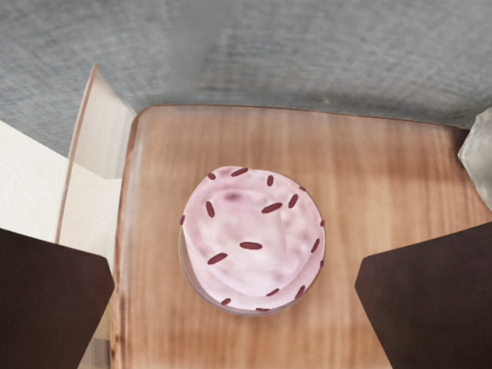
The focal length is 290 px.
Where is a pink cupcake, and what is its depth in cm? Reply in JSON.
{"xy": [259, 220], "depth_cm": 7.3}
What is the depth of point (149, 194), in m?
0.127
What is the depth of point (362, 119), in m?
0.134
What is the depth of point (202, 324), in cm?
11.6
